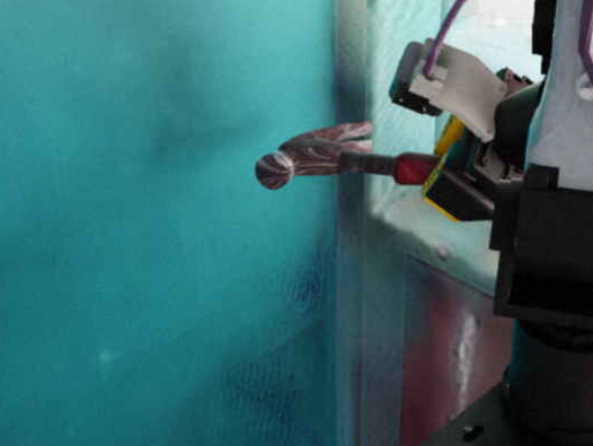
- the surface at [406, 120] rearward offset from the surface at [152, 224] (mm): 149
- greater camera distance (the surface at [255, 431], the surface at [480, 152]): surface at [255, 431]
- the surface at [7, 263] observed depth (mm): 805
